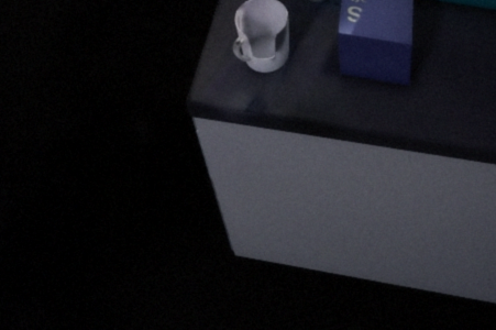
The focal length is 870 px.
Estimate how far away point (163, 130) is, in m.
1.842
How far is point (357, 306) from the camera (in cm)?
159.5
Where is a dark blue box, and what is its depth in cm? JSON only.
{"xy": [372, 46], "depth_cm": 114.1}
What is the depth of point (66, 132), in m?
1.856
